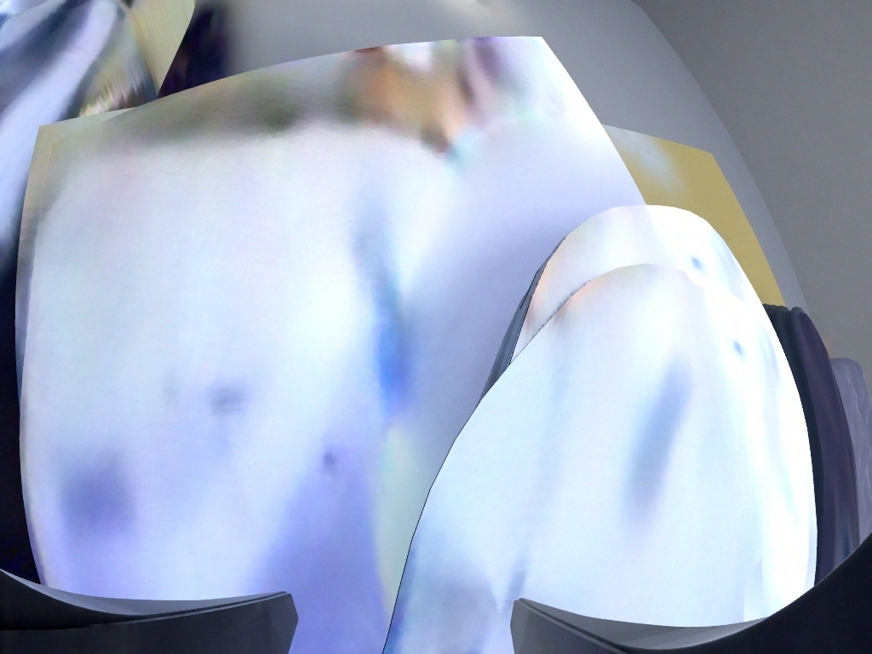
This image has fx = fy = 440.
- range to the point at 158,543 from gripper tips: 8.5 centimeters
- the point at 767,473 sideways distance from gripper: 19.0 centimeters right
- the point at 686,612 side relative to gripper (left/right): Right
